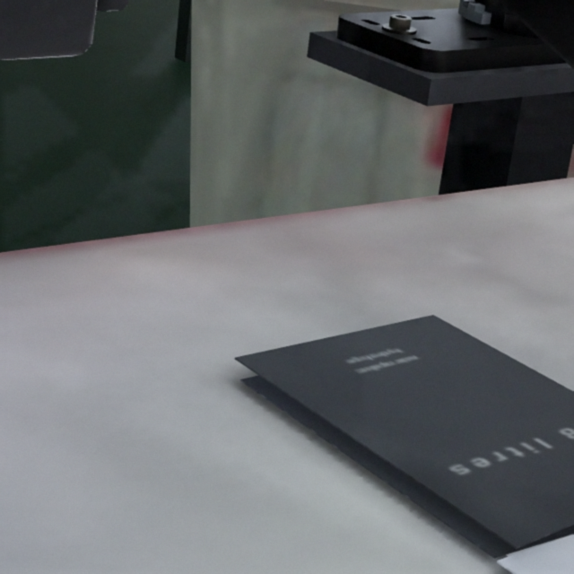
Tell me if the dark grey tag at column 367, row 387 is nearer to the camera than 20 cm.
(A) Yes
(B) No
-> B
Tell me if the spot at column 208, row 34 is nearer to the camera than 400 cm.
(A) Yes
(B) No
-> A
Tell me if the spot at column 227, row 177 is nearer to the camera than 200 cm.
(A) Yes
(B) No
-> A
Tell me if the spot at column 482, row 425 is nearer to the camera than 30 cm.
(A) Yes
(B) No
-> B
Tell me if the spot at column 392, row 430 is nearer to the camera than 80 cm.
(A) Yes
(B) No
-> A
Tell me if the spot at column 217, row 182 is nearer to the camera than 300 cm.
(A) Yes
(B) No
-> A
